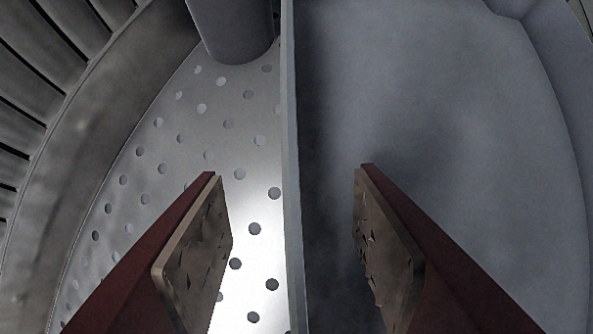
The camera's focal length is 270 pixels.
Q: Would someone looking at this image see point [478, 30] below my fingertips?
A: No.
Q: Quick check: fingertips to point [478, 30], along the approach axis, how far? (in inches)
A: 2.4 inches.
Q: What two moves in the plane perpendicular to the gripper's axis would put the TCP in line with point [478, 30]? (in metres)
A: Right: 0.106 metres / up: 0.065 metres.
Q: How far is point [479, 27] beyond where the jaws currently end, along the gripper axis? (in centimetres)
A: 6.2 centimetres.
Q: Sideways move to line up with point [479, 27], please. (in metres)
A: Right: 0.109 metres.
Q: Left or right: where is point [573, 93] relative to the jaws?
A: Right.
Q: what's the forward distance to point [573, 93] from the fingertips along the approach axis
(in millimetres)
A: 23 millimetres.
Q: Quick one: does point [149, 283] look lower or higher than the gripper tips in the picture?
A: Lower.
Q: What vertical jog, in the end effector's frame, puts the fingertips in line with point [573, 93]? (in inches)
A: Up: 1.4 inches.
